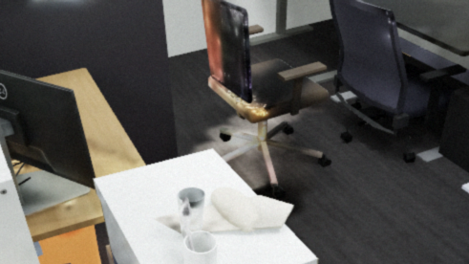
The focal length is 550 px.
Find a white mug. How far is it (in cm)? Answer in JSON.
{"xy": [196, 263], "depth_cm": 106.0}
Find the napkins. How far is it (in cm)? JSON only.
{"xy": [244, 216], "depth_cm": 121.6}
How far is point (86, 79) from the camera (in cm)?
243.1
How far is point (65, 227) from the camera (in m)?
1.622
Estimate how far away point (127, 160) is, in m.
1.886
